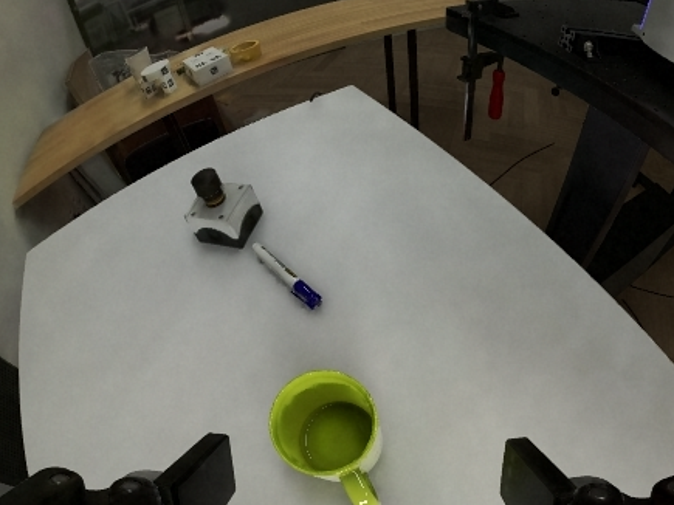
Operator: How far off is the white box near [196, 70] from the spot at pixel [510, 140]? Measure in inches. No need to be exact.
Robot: 59
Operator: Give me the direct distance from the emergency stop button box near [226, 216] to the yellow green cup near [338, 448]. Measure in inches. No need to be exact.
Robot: 12
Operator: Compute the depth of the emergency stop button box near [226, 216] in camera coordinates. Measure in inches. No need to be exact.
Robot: 19
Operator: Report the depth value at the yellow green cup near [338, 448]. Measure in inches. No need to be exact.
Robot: 13
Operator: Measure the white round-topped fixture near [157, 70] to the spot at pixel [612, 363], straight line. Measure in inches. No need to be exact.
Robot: 50
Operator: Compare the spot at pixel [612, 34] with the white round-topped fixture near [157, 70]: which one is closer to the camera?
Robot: spot at pixel [612, 34]
